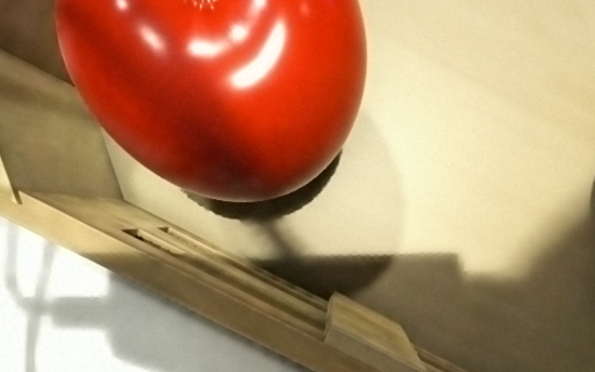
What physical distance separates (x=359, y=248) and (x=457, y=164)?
52mm

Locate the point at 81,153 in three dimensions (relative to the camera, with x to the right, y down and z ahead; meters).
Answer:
(-0.074, -0.009, 0.138)

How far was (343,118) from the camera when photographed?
8.8cm

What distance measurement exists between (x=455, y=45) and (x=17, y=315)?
0.216 metres

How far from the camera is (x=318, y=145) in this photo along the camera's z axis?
0.086m

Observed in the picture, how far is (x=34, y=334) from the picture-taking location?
6.17 inches

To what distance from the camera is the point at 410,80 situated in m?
0.140

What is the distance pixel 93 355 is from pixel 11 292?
0.145 ft

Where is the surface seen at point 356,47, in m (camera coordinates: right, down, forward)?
(0.015, -0.030, 0.084)

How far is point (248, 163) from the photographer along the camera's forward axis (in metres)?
0.082

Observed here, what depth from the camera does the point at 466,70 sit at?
0.452ft

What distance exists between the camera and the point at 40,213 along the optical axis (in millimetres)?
104

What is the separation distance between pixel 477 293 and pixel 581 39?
0.108 m

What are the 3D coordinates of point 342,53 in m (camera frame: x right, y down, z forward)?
(0.011, -0.027, 0.080)

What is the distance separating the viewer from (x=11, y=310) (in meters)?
0.159

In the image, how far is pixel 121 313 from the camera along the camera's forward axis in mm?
153
